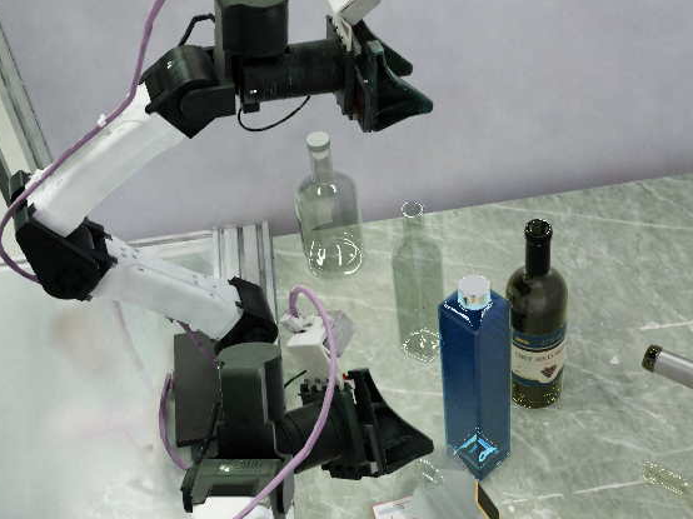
A gripper closing on the clear bottle at column 339, row 203 needs an opening of about 0.09 metres.
Going straight from the dark green bottle at column 532, row 309 to the clear empty glass bottle at column 410, row 249 covers 0.17 metres.
Seen from the camera, of the blue square bottle at column 468, row 402 and the clear bottle at column 339, row 203 the further one is the clear bottle.
In camera coordinates, the clear empty glass bottle at column 410, row 249 has a depth of 1.33 metres.
